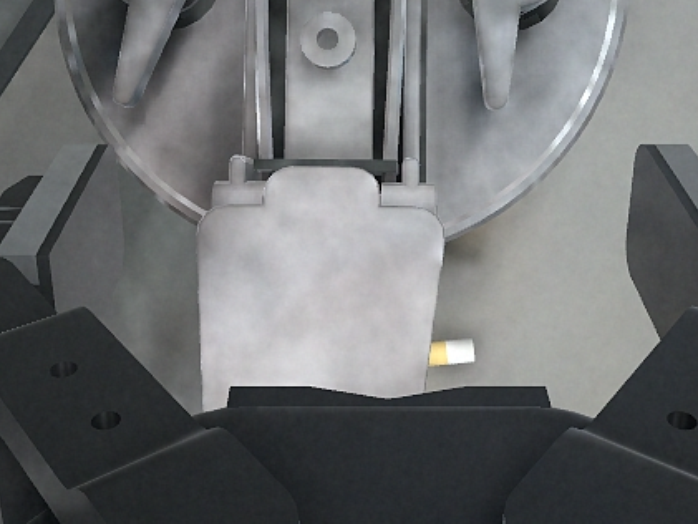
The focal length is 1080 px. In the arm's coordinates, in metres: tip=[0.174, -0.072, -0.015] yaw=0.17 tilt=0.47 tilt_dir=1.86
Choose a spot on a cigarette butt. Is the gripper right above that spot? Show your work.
Cigarette butt: at (450, 350)
Spot straight below the gripper: (377, 191)
Error right in the picture ≈ 0.018 m
Error up in the picture ≈ -0.046 m
Picture right, in the arm's axes = (cos(yaw), sin(yaw)) = (cos(0.17), sin(0.17)) = (0.986, 0.169)
Picture up, in the arm's axes = (-sin(yaw), cos(yaw)) = (-0.169, 0.986)
Move = error right · picture right + error up · picture up = 0.018 · (0.986, 0.169) + (-0.046) · (-0.169, 0.986) = (0.026, -0.042) m
Target = tip + move = (0.174, -0.072) + (0.026, -0.042) = (0.200, -0.114) m
Length of the move = √(0.026² + (-0.042)²) = 0.049 m
Lined up (within 0.02 m)? 0.049 ≥ 0.02, so no
